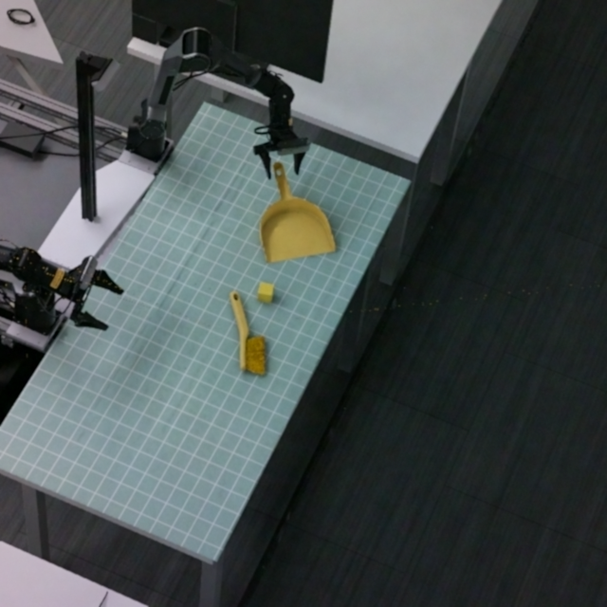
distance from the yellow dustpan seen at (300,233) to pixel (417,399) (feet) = 3
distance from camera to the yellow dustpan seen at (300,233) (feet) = 15
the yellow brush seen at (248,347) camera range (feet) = 15
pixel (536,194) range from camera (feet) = 19
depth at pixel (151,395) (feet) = 14
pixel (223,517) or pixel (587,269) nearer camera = pixel (223,517)
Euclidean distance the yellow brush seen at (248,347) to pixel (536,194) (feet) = 5
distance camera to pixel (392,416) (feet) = 17
